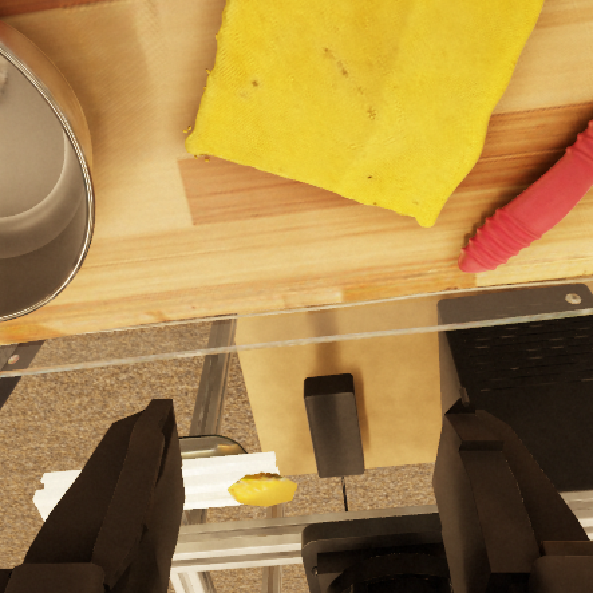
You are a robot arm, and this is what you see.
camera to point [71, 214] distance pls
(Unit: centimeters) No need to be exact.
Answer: Estimated at 26 cm.
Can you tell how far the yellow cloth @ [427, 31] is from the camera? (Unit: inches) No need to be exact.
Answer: That's 9 in.
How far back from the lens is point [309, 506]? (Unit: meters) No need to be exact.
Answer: 1.17 m or so.
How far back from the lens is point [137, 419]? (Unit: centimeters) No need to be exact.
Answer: 12 cm or so.
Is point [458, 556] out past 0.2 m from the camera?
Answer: No.
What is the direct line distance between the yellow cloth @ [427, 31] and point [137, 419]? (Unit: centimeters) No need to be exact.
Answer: Straight line: 17 cm.
